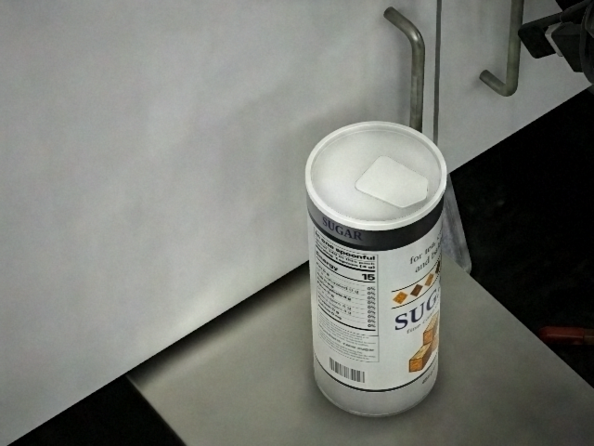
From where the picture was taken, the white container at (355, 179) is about 1.014 metres away.
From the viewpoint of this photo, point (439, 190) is 1.002 metres away.
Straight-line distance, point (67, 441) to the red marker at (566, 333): 0.543 metres.
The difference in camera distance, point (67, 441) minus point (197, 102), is 0.337 metres.
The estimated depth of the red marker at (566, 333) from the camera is 1.705 metres.
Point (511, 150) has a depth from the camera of 1.799 metres.
